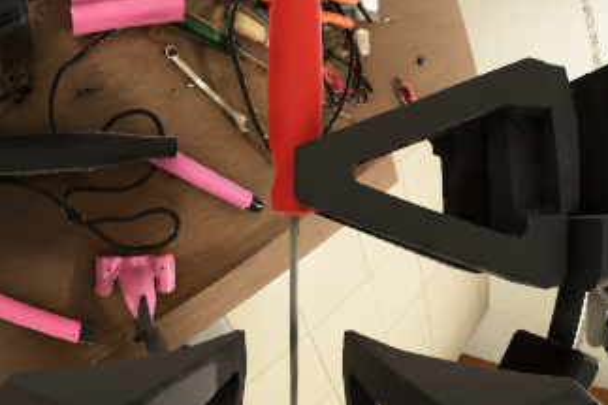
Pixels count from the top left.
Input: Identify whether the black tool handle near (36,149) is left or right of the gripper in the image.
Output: Left.
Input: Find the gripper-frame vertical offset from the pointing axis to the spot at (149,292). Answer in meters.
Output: Down: 0.056 meters.
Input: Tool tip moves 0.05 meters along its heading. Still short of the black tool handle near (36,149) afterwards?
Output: Yes.
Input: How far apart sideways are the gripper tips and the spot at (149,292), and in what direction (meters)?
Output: Left: 0.126 meters.
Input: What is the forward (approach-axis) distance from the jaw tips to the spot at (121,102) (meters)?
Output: About 0.183 meters.
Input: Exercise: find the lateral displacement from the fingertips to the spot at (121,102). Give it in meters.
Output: Left: 0.158 meters.
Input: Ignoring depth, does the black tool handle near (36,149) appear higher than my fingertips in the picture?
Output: Yes.
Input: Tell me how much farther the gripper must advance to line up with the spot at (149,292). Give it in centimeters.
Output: About 15.8 centimeters.
